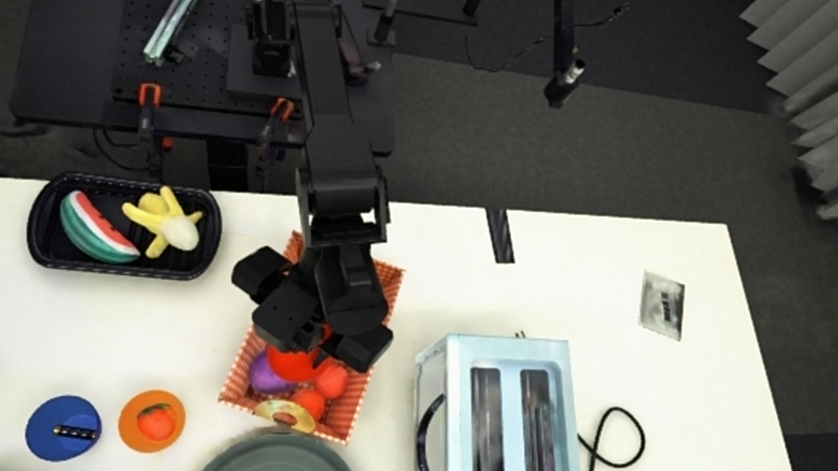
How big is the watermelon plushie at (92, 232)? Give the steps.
Real span ≈ 12.2 cm
Opposite edges: (62, 201), (122, 263)
Apparent span = sqrt((122 - 62)^2 + (263 - 201)^2) = 86 px
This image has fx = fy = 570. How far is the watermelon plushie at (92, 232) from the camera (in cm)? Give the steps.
Depth = focal length * real span / apparent span = 570 * 12.2 / 86 = 80.9 cm
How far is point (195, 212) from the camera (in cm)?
91.1
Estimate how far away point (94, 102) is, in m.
0.912
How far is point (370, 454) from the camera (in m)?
0.861
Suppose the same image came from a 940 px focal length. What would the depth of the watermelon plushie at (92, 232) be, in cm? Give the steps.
Depth = focal length * real span / apparent span = 940 * 12.2 / 86 = 133.3 cm
